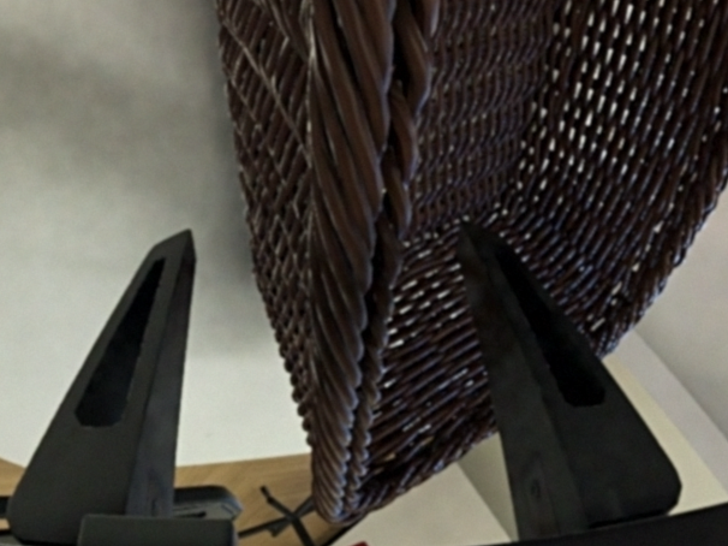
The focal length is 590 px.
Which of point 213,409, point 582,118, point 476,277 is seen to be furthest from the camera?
point 213,409

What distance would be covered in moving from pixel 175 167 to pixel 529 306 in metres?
0.130

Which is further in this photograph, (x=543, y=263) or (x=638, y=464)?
(x=543, y=263)

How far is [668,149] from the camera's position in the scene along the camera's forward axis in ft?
0.738

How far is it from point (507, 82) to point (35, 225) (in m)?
0.189

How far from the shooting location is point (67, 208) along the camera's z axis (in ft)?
0.569

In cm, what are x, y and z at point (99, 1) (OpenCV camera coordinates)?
(-6.8, -7.4, 13.5)

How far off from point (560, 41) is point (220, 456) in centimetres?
30.5

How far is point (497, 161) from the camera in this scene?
270 mm

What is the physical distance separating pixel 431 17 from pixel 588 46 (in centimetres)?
18.7

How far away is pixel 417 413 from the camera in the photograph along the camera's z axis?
25.0 cm

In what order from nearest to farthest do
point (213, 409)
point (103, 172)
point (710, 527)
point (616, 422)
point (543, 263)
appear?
point (710, 527) → point (616, 422) → point (103, 172) → point (543, 263) → point (213, 409)

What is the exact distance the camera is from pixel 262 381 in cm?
31.9

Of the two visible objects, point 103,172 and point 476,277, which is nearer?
point 476,277

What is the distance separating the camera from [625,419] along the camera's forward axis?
0.081 meters

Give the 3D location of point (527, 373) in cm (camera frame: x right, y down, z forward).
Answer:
(2.6, 1.6, 9.1)

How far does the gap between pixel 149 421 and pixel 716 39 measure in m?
0.222

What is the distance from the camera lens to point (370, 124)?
7.9 centimetres

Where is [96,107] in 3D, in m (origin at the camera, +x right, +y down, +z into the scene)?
(-0.077, -0.050, 0.156)

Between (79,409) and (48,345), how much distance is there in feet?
0.499

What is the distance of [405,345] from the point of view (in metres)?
0.259

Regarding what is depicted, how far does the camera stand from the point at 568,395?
0.098 meters

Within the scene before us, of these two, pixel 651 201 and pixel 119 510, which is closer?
pixel 119 510
